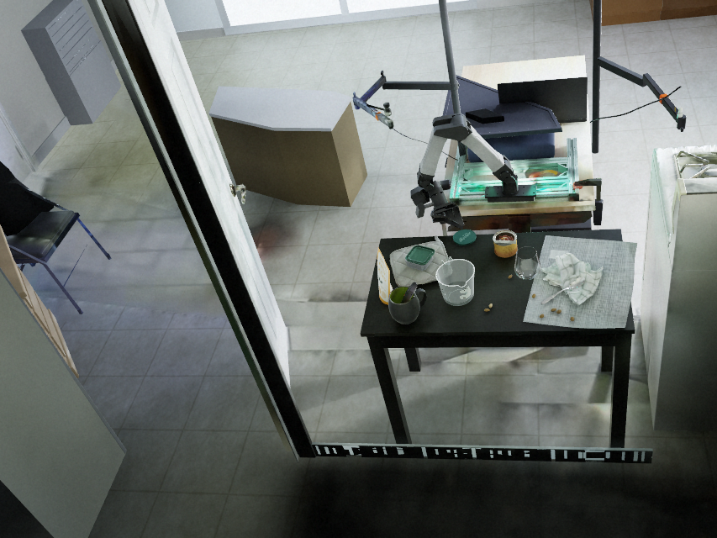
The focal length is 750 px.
Tell me if the grey woven placemat at (619, 277) is nearer to the camera than 6.2 metres. Write 1 for yes and 0 for no.
1
what depth is pixel (436, 154) at
Measure in m. Round it. Tell me briefly.
Estimated at 2.8 metres.
Estimate the distance between the camera and the clear round glass at (522, 266). Measure in m. Round it. Answer in a sentence.
It's roughly 2.6 metres from the lens.
